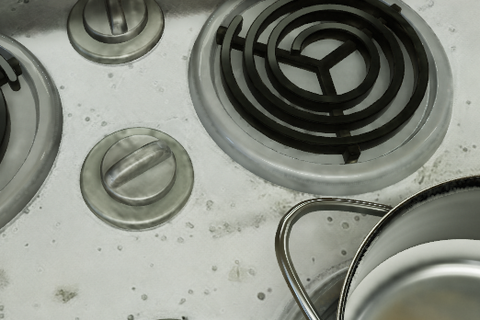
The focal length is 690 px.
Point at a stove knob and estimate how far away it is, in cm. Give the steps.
Pixel: (141, 161)
Edge pixels: (100, 170), (176, 170)
Span in pixels = 176 - 100 = 76 px
True span ≈ 3.5 cm
Depth = focal length * true span / span in pixels = 690 * 3.5 / 76 = 31.8 cm
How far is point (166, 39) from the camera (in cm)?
37.5
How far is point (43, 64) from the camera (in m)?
0.366
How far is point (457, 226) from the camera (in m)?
0.265
